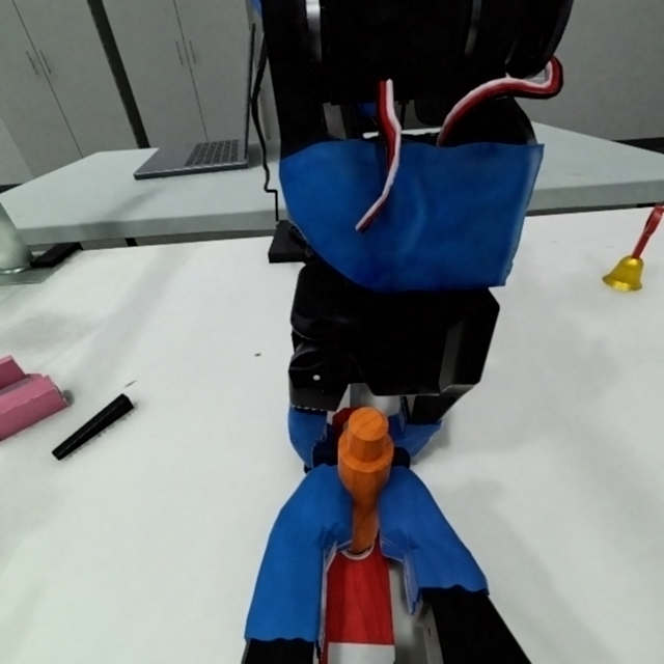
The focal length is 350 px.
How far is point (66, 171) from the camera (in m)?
0.788
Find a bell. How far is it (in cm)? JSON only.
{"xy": [628, 277], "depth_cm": 28.7}
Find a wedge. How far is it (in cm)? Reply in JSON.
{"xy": [86, 434], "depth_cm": 19.5}
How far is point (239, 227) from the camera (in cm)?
52.3
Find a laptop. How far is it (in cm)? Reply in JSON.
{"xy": [203, 153], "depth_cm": 79.6}
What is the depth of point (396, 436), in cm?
15.8
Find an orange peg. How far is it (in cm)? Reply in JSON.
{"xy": [370, 447], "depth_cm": 8.7}
